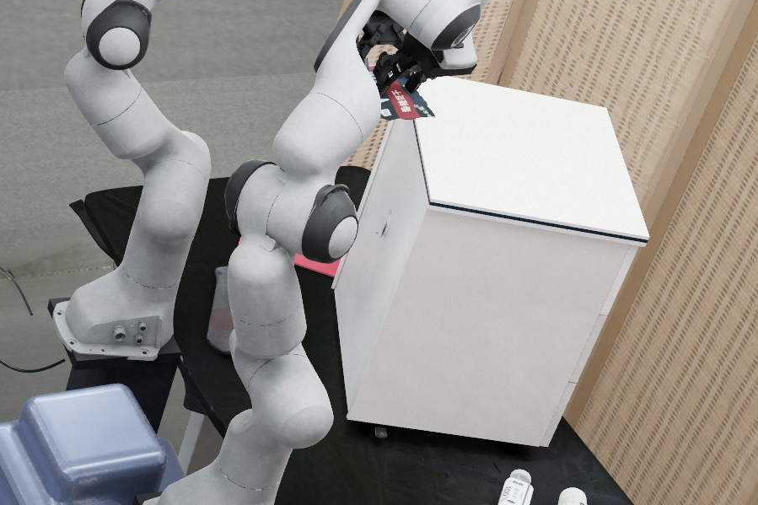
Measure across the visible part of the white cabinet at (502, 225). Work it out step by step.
Real span ≈ 65.4 cm
Edge pixels: (431, 431), (547, 96)
Span in the image = √((547 − 431)² + (431 − 96)²) = 355 px
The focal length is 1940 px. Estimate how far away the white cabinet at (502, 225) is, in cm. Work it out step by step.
Distance = focal length × real span / span in the image = 1940 × 65.4 / 355 = 357.4 cm
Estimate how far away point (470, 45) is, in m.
3.148
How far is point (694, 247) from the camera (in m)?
4.157
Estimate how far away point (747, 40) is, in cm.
398.7
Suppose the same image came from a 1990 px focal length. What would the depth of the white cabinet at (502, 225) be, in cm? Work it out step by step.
Distance = focal length × real span / span in the image = 1990 × 65.4 / 355 = 366.6 cm
